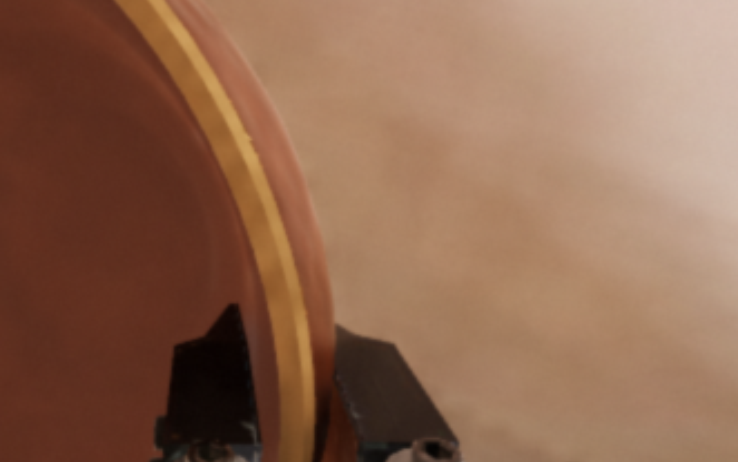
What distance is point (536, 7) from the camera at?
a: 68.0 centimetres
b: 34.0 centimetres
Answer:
b
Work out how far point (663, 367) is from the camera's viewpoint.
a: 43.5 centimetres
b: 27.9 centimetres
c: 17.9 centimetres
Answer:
a
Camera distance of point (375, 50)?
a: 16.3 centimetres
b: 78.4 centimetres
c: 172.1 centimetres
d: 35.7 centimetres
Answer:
d
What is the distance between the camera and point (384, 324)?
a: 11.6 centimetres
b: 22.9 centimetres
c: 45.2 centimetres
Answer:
c
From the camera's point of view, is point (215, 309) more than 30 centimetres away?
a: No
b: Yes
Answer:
a
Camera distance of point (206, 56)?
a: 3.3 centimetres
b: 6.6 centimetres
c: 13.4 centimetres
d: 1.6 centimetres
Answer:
b
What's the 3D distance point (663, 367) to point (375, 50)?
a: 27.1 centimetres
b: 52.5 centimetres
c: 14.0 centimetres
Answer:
a
